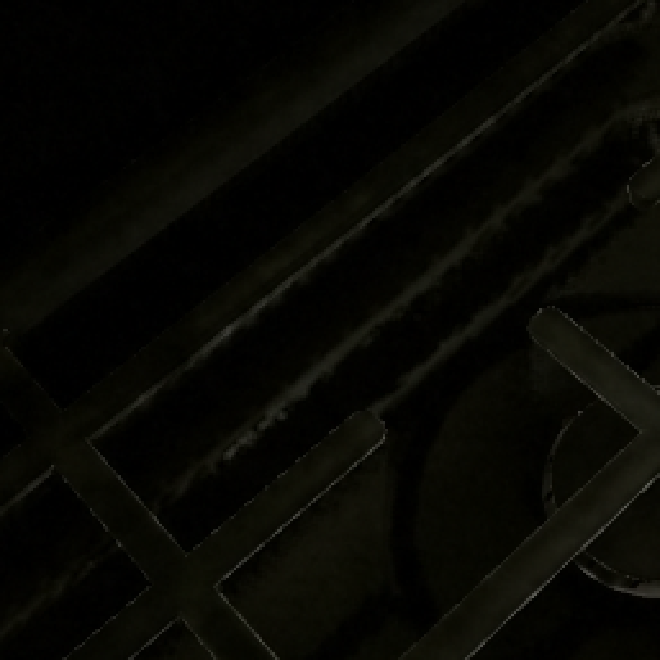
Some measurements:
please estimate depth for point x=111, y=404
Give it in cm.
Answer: 26.8cm
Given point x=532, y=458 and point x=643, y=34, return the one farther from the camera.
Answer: Point x=643, y=34
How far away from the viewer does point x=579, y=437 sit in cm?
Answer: 28.1cm
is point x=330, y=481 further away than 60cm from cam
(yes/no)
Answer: No
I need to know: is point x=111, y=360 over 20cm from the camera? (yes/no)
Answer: Yes
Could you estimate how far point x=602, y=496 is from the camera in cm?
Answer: 23.7cm
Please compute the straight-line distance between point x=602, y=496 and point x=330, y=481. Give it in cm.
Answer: 6.2cm
